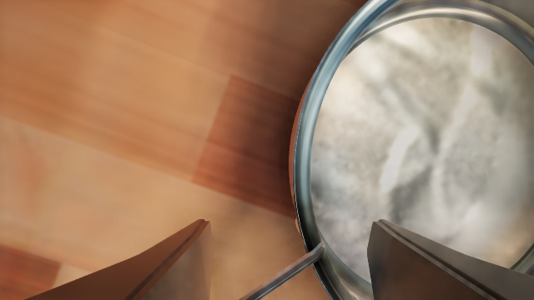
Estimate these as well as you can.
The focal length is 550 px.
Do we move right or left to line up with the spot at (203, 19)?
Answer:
left
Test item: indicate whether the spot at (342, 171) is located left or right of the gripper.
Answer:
right
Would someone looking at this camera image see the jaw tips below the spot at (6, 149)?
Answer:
yep
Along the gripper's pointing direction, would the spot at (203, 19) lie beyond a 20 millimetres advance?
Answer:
yep
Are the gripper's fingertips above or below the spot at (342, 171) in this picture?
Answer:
below
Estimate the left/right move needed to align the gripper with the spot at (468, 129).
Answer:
5.2 centimetres to the right
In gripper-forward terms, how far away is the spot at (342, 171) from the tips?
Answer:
approx. 2.9 centimetres
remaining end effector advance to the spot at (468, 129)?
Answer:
approx. 4.2 centimetres
